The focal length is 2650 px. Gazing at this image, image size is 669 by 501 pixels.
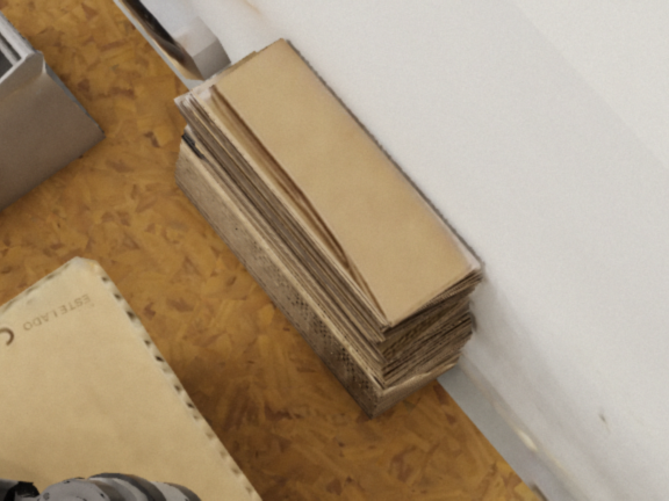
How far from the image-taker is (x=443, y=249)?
5.989ft

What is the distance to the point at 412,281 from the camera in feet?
5.961

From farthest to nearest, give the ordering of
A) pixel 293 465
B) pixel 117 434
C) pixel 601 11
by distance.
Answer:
pixel 293 465 > pixel 117 434 > pixel 601 11

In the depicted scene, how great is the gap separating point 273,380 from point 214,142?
0.235 m

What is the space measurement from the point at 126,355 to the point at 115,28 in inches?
18.32

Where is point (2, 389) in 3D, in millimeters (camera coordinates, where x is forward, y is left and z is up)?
(1790, 225, -94)

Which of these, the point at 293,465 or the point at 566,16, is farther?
the point at 293,465

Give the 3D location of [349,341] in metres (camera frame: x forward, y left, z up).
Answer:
(1.947, -0.011, -0.067)

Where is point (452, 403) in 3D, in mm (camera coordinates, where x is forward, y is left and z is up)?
(2062, -92, -119)

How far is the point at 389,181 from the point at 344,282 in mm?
77

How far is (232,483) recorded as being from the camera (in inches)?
69.34

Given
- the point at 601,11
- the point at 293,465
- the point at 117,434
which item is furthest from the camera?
the point at 293,465

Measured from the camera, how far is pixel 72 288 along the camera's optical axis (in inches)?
71.84

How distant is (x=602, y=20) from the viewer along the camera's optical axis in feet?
4.504

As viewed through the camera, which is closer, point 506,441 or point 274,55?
point 274,55

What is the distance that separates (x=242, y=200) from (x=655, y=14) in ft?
2.294

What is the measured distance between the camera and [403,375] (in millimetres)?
1939

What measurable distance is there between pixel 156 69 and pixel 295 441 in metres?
0.342

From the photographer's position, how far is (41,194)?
6.997ft

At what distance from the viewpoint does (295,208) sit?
1839mm

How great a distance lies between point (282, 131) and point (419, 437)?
1.033 ft

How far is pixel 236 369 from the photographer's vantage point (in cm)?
207.4

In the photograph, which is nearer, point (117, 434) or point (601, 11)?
point (601, 11)
